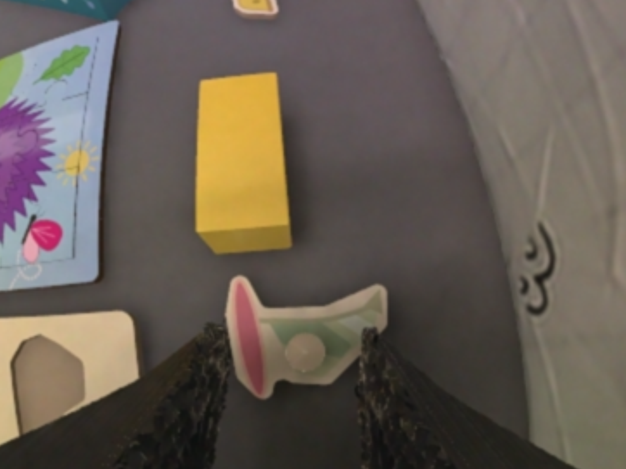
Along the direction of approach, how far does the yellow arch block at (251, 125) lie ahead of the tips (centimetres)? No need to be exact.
Still 5 centimetres.

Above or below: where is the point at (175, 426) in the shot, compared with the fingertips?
The point at (175, 426) appears below the fingertips in the shot.

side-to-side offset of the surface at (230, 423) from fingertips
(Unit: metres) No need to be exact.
Looks like 0.02 metres left.

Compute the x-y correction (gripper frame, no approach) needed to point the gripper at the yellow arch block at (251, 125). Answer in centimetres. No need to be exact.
You'd move 2 centimetres left and 5 centimetres up.

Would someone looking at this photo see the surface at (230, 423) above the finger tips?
No.

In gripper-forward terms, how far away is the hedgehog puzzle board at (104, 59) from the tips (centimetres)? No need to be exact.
11 centimetres along the approach axis.

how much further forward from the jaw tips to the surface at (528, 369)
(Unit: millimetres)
15 millimetres from the fingertips.

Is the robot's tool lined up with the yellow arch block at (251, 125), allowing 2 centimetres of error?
no

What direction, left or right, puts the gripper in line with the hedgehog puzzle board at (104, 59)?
Going by the photo, left.

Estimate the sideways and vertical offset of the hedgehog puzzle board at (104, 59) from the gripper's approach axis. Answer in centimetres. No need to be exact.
Shift 10 centimetres left and 7 centimetres up.

